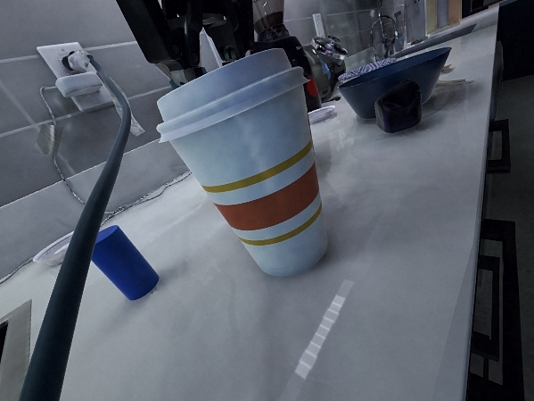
Input: Grasp planning: width of the white lid @ <258, 79>? Reply in plain English.
Output: The width across the white lid @ <258, 79> works out to 0.020 m.
Input: The white lid @ <258, 79> is how far from the camera? Reply in plain English.
Output: Relative to the camera, the white lid @ <258, 79> sits at a depth of 0.097 m.
Input: Could you tell me how long the white lid @ <258, 79> is in the real world? Reply in plain English.
Output: The maximum extent of the white lid @ <258, 79> is roughly 0.068 m.
Input: Now find how far the white lid @ <258, 79> is from the blue cylinder @ <131, 280>. Reply in plain English.
Output: The distance from the blue cylinder @ <131, 280> to the white lid @ <258, 79> is 0.186 m.
Input: Camera-to-blue cylinder @ <131, 280> range? Reply in plain English.
Output: The distance from the camera to the blue cylinder @ <131, 280> comes out to 0.187 m.
